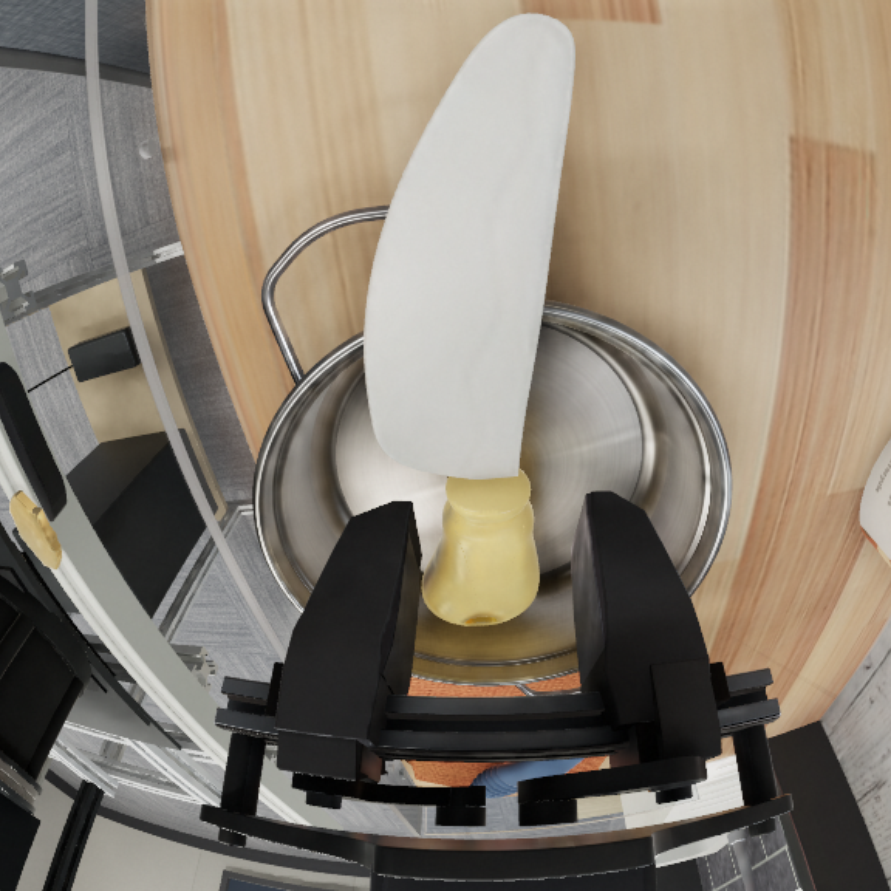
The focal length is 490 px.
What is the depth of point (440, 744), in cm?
6.6
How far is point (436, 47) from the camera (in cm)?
7.4
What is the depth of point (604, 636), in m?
0.07
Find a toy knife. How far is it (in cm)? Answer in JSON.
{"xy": [446, 294], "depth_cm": 6.4}
